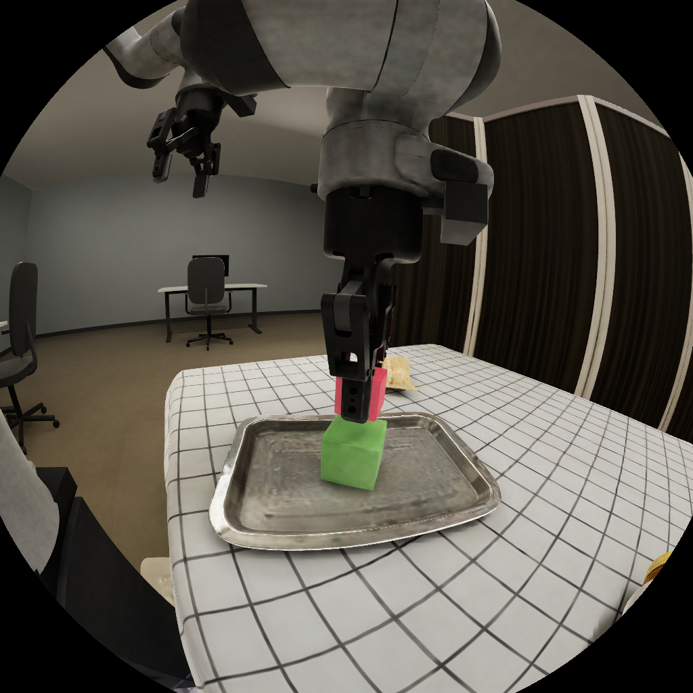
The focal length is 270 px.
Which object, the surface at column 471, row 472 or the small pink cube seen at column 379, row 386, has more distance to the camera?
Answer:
the surface at column 471, row 472
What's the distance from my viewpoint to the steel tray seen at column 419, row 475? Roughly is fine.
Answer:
about 24 cm
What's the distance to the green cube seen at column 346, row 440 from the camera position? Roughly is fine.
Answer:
about 21 cm
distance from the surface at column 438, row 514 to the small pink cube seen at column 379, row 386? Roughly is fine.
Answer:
about 13 cm
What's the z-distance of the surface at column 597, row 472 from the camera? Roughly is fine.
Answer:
about 20 cm
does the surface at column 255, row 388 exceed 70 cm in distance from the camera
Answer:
no
